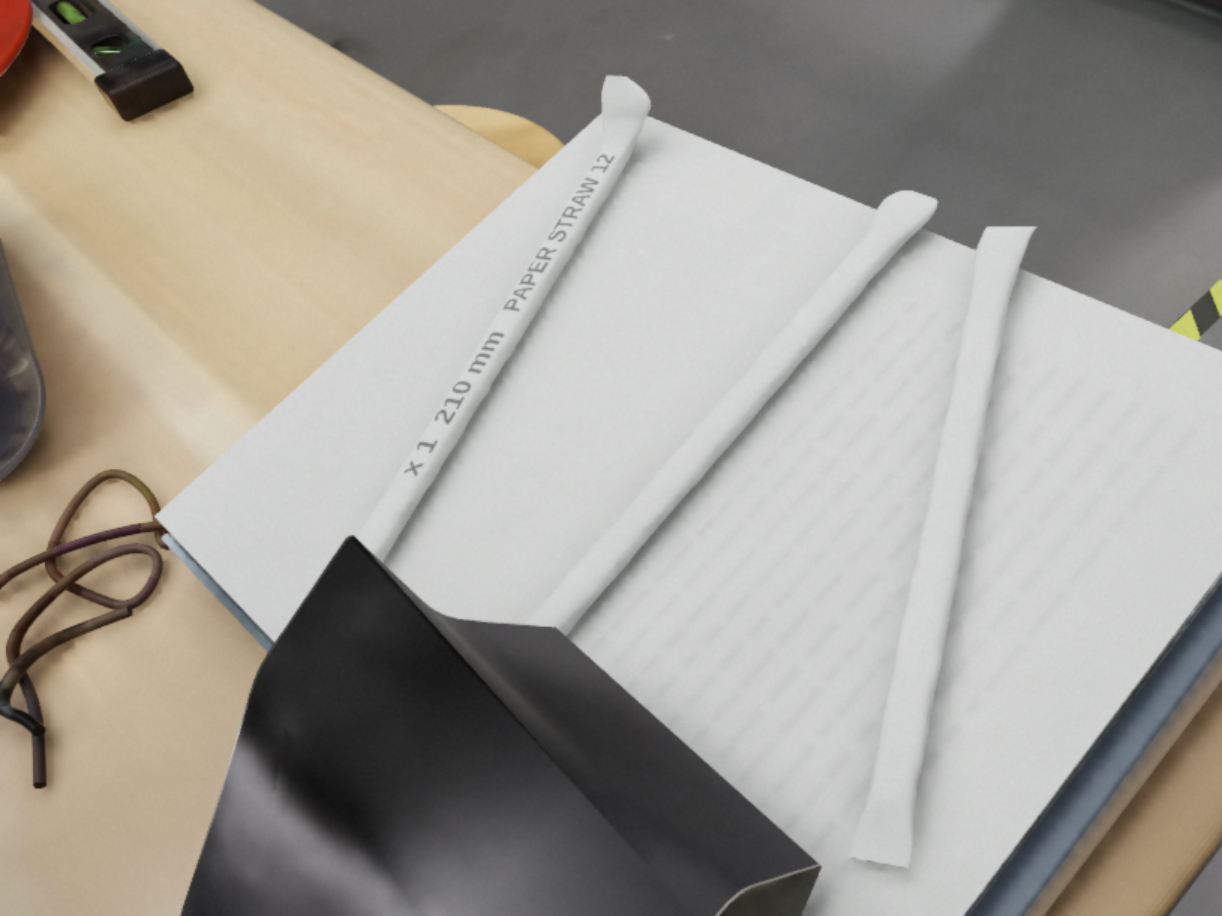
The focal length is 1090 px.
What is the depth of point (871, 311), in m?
0.319
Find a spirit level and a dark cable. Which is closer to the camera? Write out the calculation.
Spirit level: at (84, 26), depth ~ 58.5 cm
Dark cable: at (9, 682), depth ~ 34.2 cm
Comparison: 34.2 < 58.5
Closer to the camera: dark cable
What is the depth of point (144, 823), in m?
0.317
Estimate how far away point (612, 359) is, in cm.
33.5
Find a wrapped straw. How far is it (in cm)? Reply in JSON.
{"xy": [590, 579], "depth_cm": 28.5}
